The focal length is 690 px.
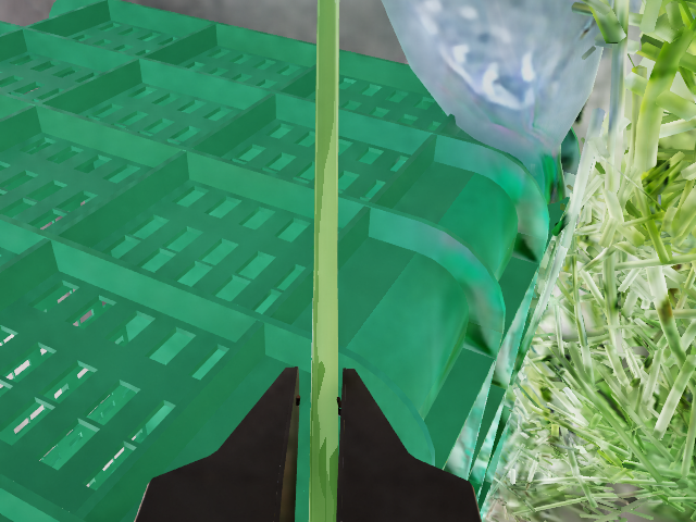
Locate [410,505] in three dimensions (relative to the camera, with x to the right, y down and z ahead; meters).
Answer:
(0.006, 0.022, 0.061)

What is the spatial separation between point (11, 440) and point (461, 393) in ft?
1.641

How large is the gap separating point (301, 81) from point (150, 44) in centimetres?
13.8

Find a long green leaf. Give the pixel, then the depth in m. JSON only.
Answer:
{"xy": [330, 368], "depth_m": 0.090}

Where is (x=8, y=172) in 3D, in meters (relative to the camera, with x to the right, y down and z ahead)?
(-0.163, -0.042, 0.329)

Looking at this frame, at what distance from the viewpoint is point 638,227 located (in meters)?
0.350

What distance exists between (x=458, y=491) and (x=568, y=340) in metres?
0.441

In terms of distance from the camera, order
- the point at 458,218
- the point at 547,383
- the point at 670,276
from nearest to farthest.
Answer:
1. the point at 458,218
2. the point at 670,276
3. the point at 547,383

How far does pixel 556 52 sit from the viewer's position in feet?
1.057

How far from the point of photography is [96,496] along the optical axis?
0.574 feet

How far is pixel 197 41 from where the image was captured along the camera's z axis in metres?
0.458

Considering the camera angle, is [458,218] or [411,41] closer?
[458,218]

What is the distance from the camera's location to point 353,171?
345 mm

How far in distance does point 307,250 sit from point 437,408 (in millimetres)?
84

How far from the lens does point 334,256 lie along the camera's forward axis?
96 millimetres

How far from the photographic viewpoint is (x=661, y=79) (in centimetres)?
29.1

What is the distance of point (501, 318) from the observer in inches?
11.41

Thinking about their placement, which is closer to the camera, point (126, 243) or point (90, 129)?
point (90, 129)
